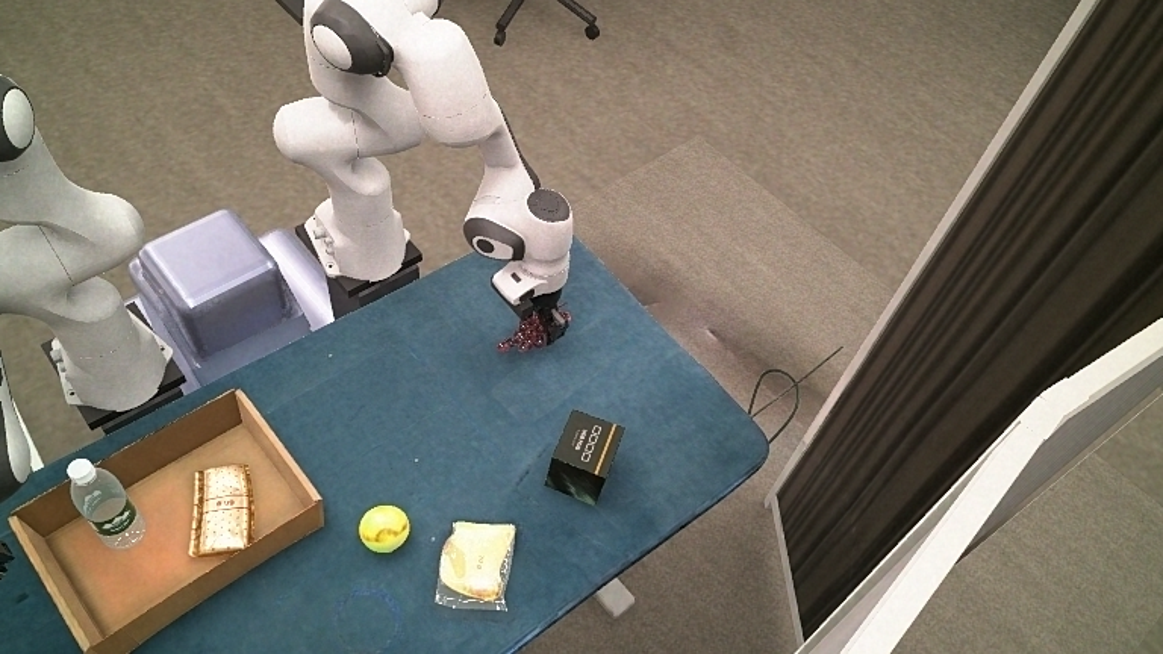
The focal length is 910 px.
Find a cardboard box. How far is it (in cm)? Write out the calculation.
Position in the image: (161, 482)
Opposite edges: (128, 446), (213, 594)
Span in pixels = sqrt((213 - 128)^2 + (594 - 446)^2) = 171 px
Actual span: about 27.4 cm
Distance = focal length * actual span / span in pixels = 910 * 27.4 / 171 = 145.8 cm
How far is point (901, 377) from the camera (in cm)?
165.7
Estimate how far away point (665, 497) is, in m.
1.585
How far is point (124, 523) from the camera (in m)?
1.374
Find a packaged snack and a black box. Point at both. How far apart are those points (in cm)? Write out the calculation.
Packaged snack: at (224, 497), depth: about 147.0 cm
Black box: at (594, 442), depth: about 149.8 cm
Offset in the image plane: about 60.4 cm
Depth offset = 149.8 - 147.0 = 2.8 cm
Distance = sqrt(offset in the image plane^2 + depth offset^2) = sqrt(60.4^2 + 2.8^2) = 60.5 cm
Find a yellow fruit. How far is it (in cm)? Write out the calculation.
Position in the image: (385, 526)
Opposite edges: (366, 546), (401, 511)
Span in pixels = sqrt((401 - 366)^2 + (546 - 511)^2) = 49 px
Actual span: about 7.4 cm
Distance = focal length * actual span / span in pixels = 910 * 7.4 / 49 = 137.4 cm
